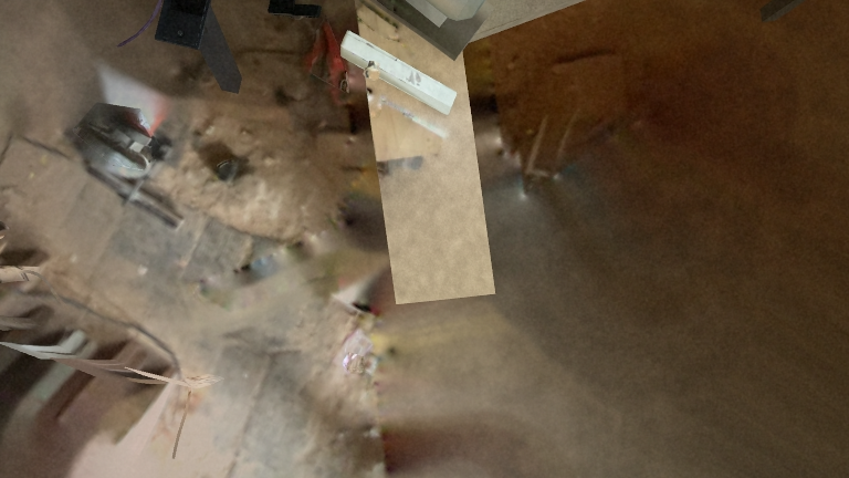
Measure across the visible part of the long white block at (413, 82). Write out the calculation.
Real span ≈ 27.4 cm
Edges: (342, 42), (452, 105)
Span in pixels = √((452 − 342)² + (105 − 42)²) = 127 px
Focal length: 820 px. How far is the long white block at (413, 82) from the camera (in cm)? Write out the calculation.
Depth = focal length × real span ÷ span in pixels = 820 × 27.4 ÷ 127 = 176.9 cm
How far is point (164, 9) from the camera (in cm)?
180.9
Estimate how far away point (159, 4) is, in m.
1.657
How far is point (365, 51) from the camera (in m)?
1.783
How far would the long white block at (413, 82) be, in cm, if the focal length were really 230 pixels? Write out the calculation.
Depth = focal length × real span ÷ span in pixels = 230 × 27.4 ÷ 127 = 49.6 cm
